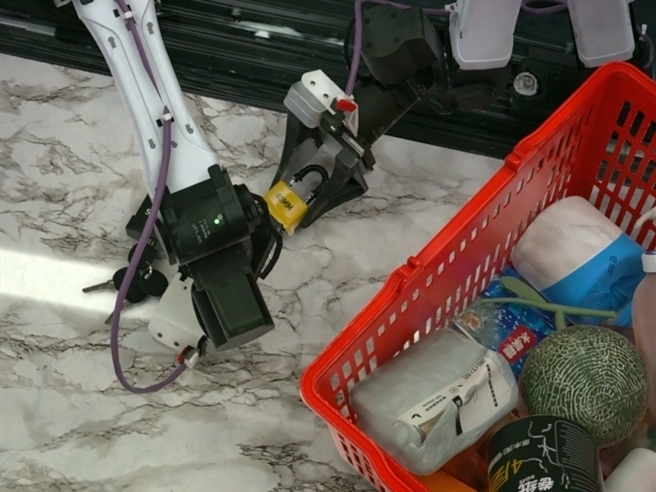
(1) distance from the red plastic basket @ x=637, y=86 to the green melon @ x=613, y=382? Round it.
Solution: About 1 ft.
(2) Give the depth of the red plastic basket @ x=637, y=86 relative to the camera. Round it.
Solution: About 4 ft.
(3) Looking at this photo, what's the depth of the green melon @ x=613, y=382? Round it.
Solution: About 4 ft.
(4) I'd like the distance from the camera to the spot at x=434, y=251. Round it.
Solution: About 4 ft.
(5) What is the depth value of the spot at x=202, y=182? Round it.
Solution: About 4 ft.
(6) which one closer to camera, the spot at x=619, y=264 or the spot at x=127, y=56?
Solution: The spot at x=127, y=56.
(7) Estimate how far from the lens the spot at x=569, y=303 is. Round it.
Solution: About 4 ft.
